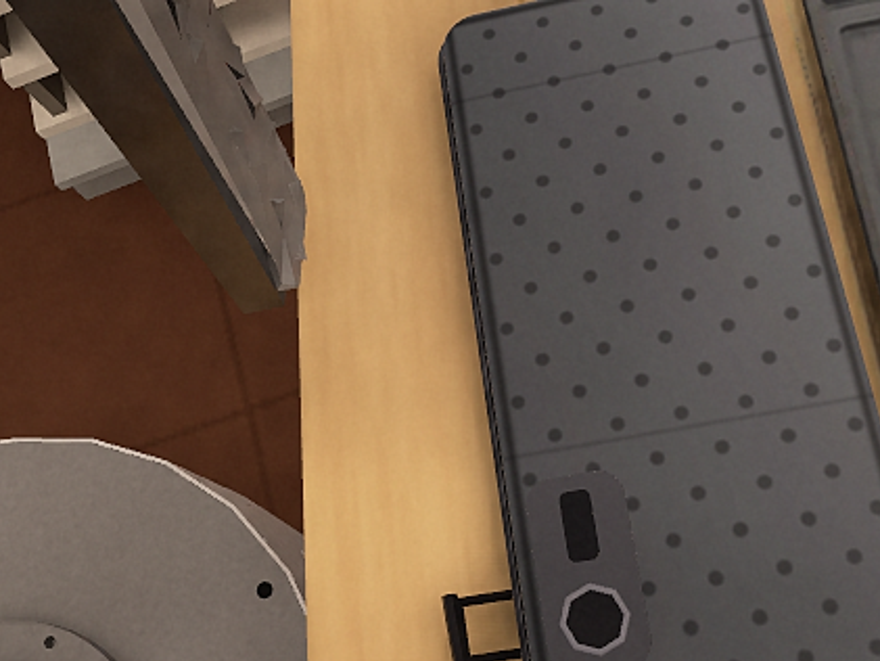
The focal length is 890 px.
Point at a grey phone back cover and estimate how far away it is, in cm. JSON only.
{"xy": [649, 467], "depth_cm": 17.1}
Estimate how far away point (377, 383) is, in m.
0.199
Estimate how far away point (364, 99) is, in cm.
22.1
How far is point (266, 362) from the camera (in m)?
1.088
